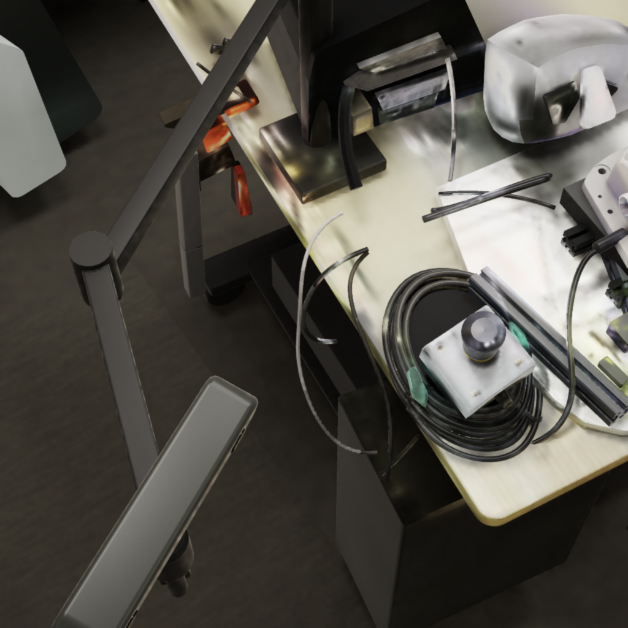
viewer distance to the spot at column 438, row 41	121 centimetres
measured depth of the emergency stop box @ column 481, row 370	105 centimetres
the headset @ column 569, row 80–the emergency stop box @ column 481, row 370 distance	38 centimetres
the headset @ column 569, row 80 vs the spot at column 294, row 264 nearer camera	The headset @ column 569, row 80
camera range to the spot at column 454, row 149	126 centimetres
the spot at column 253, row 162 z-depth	131 centimetres
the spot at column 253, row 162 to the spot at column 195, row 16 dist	25 centimetres
